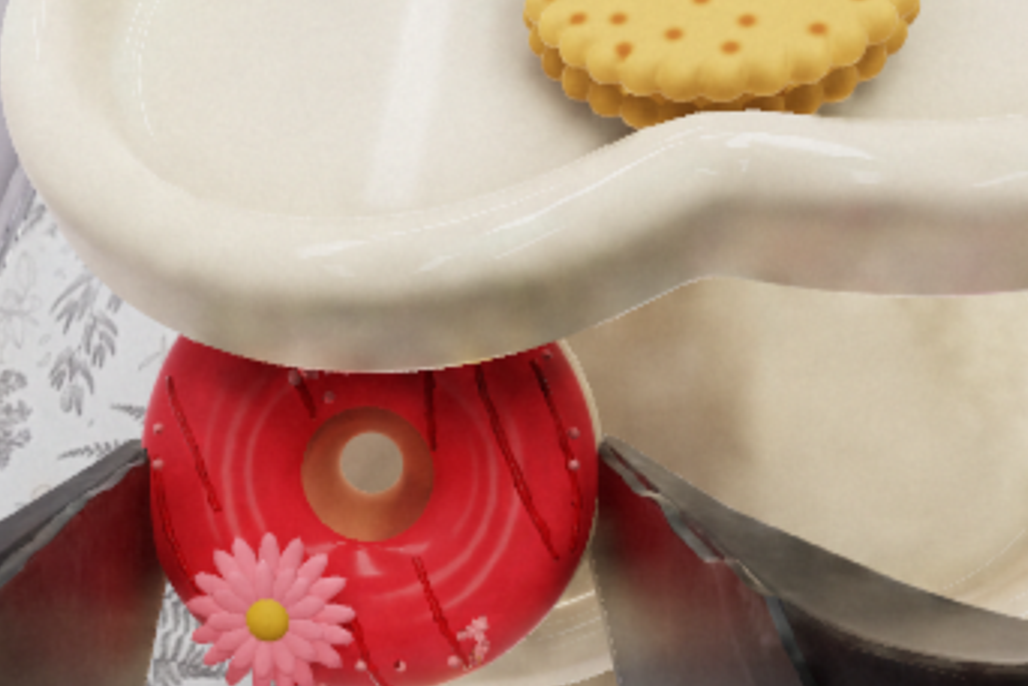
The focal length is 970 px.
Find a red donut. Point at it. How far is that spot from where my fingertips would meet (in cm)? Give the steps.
Where the fingertips would meet: at (370, 427), depth ≈ 14.2 cm
Red donut: at (284, 582), depth ≈ 12.4 cm
Ahead = object depth - fingertip depth = 12.4 - 14.2 = -1.8 cm
Right of the fingertips ≈ -1.1 cm
Down from the fingertips ≈ 1.9 cm
Total distance = √(ahead² + right² + down²) = √((-1.8)² + (-1.1)² + 1.9²) = 2.8 cm
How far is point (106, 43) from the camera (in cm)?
14.5
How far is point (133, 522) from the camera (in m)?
0.13
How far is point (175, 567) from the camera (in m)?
0.14
